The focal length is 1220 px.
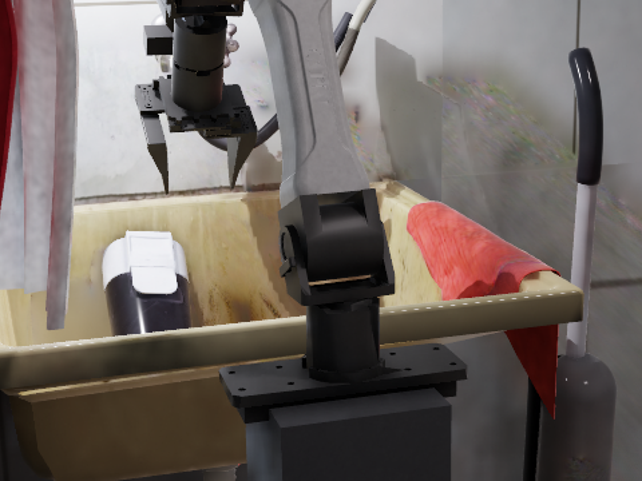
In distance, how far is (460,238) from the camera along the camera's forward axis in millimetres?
1474

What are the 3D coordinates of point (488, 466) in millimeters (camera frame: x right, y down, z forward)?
(274, 370, 1974)

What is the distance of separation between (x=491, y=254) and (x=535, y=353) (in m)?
0.13

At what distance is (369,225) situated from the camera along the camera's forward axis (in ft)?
3.22

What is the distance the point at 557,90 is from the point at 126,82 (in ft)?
2.12

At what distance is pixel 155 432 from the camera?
4.789ft

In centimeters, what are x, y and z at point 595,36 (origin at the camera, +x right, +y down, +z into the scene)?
(41.6, -30.9, 182.9)

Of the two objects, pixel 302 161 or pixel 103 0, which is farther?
pixel 103 0

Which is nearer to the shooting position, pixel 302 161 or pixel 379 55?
pixel 302 161

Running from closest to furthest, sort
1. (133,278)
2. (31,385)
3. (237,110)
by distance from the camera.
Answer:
(31,385)
(237,110)
(133,278)

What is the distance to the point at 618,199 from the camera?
75.15 inches

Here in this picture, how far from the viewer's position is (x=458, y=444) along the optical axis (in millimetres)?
1947

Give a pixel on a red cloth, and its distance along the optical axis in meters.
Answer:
(488, 258), 1.395 meters

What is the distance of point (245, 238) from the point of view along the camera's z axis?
68.54 inches

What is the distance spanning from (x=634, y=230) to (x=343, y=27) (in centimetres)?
60.2

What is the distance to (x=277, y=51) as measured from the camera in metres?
1.01

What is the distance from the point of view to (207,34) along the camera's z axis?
1.29 m

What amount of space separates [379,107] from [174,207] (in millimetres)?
330
